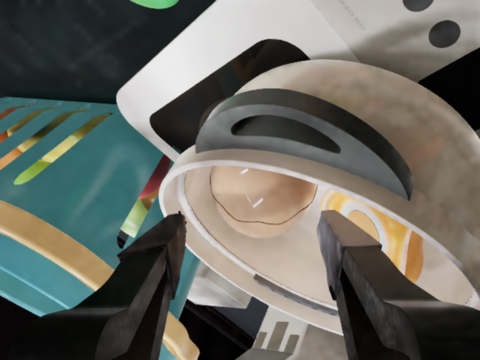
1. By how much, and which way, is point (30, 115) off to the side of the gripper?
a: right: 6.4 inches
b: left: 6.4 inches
b
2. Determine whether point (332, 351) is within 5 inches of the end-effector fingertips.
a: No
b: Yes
a
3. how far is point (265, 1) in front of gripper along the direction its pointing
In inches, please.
0.7 inches.
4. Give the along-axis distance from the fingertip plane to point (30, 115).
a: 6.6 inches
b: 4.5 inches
a
